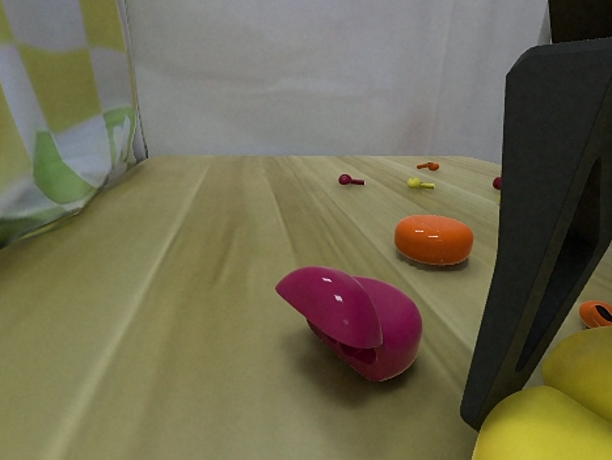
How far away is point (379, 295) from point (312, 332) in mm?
36

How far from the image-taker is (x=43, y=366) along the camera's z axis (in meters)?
0.125

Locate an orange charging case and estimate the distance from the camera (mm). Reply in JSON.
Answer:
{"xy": [444, 232], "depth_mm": 198}

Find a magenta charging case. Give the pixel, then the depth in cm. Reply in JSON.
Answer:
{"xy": [376, 342], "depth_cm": 10.2}

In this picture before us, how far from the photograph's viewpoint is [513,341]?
2.40 inches

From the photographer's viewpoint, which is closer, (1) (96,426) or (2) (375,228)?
(1) (96,426)

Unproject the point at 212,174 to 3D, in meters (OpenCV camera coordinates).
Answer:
(-0.124, -0.073, 0.449)

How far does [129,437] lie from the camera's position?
0.324 feet

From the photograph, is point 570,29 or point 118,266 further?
point 118,266

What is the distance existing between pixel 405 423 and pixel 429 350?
39 millimetres

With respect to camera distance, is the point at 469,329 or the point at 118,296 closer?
the point at 469,329

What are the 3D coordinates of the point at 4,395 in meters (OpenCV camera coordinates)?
(-0.100, 0.055, 0.112)

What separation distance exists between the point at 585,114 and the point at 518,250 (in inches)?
1.08

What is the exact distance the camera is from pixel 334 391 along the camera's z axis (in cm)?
11.5

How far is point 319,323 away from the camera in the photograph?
0.336 feet

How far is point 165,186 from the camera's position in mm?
382

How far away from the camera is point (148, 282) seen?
0.183m

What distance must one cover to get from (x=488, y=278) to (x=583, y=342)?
0.454 feet

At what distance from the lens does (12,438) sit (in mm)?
98
